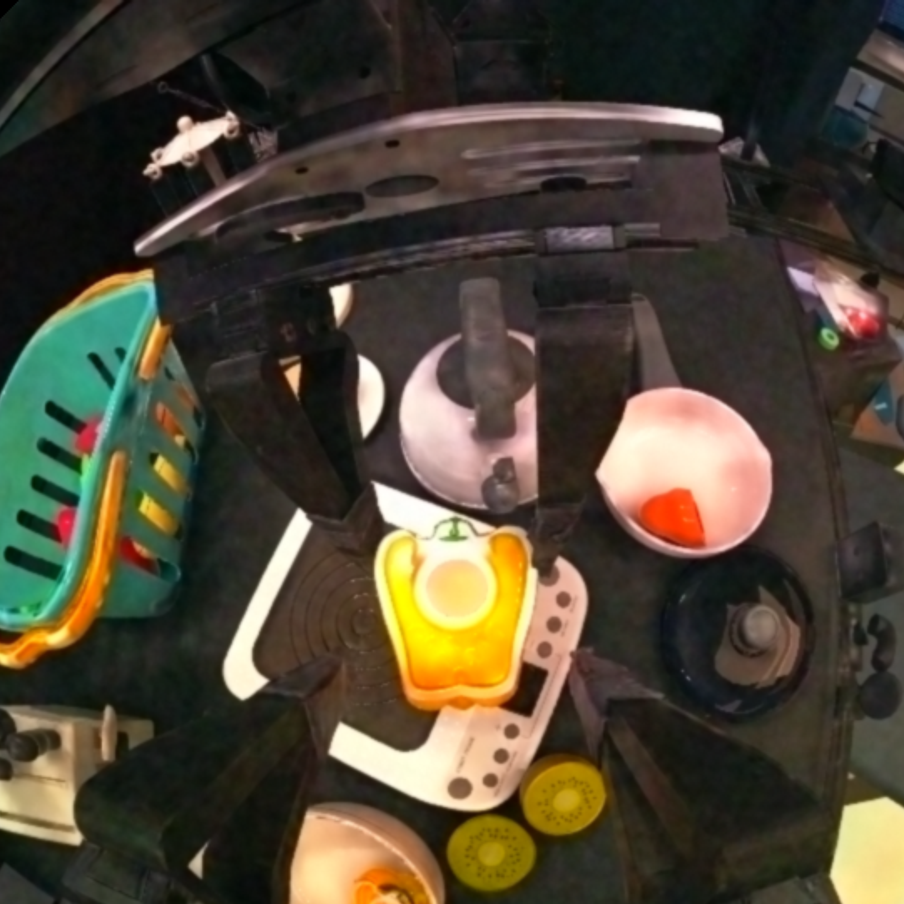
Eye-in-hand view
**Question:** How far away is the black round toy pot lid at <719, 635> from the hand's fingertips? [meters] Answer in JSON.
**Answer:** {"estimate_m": 0.192}

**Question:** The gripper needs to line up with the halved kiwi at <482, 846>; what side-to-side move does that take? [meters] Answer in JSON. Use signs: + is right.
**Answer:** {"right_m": 0.003}

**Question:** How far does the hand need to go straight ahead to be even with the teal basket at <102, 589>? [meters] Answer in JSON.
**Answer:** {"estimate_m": 0.041}

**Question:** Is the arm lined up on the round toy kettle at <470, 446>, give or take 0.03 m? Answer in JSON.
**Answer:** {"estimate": true}

